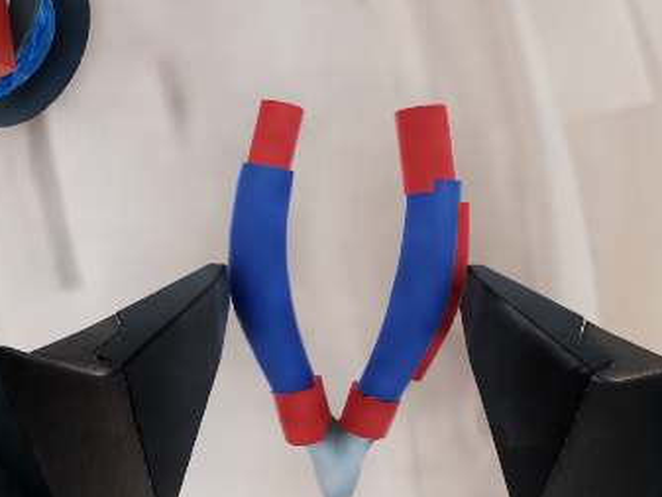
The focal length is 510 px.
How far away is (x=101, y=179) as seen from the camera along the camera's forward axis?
157mm

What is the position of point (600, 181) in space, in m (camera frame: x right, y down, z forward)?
(0.094, -0.021, 0.159)

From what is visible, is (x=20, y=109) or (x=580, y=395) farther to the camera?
(x=20, y=109)

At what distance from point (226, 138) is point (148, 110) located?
0.029 m

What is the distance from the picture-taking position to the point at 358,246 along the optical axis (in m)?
0.161

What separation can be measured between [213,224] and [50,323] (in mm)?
73

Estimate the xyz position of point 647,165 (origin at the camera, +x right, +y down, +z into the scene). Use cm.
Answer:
(11.6, -2.7, 15.9)

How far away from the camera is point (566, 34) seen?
0.153 metres

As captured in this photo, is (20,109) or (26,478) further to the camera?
(20,109)

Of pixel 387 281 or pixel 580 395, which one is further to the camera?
pixel 387 281

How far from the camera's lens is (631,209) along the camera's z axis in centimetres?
16.0

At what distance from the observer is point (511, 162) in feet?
0.518

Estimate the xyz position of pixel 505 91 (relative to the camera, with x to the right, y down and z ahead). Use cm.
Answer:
(5.8, -5.1, 15.5)

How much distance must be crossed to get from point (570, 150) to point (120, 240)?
0.155m

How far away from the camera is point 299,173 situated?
0.518 feet

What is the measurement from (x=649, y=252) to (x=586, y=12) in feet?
0.293

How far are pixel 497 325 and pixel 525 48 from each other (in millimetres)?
110

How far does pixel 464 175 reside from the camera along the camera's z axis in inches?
6.23

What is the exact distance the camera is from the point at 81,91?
15.4 centimetres

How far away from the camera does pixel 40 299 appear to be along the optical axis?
6.37 inches

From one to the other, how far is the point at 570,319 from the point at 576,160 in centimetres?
10.2
